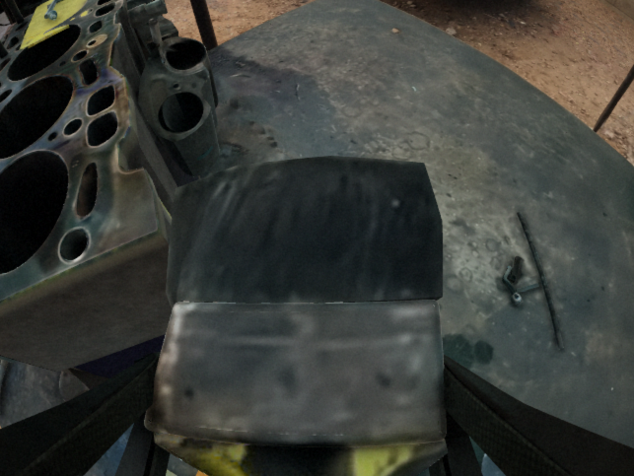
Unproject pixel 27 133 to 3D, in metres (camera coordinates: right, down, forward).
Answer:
(-0.227, -0.082, 0.212)

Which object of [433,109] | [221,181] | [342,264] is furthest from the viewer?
[433,109]

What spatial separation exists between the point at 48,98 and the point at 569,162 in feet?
2.177

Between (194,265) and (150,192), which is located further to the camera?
(150,192)

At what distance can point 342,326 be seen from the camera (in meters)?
0.086

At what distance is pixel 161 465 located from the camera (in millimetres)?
74

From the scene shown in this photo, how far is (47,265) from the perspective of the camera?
13.1cm

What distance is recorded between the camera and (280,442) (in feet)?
0.241

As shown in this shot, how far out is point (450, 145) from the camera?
1.563 ft

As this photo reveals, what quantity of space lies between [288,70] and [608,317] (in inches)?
23.67

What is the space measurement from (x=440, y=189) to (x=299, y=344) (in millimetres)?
401

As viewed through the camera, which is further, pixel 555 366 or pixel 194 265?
pixel 555 366

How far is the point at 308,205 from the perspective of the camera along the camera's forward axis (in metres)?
0.107

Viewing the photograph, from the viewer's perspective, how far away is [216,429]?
0.073 metres

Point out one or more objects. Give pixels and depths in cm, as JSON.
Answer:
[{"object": "small bent metal hardware", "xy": [512, 278], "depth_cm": 38.0}, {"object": "dark rod", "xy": [530, 245], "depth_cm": 40.0}, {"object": "wide paint brush", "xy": [325, 388], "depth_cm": 7.9}, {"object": "grey engine cylinder block", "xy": [83, 150], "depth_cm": 16.0}]

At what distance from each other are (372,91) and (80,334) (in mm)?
501

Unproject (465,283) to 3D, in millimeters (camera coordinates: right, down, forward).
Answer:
(168, 51, 384)

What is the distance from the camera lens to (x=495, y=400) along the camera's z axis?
2.49 inches
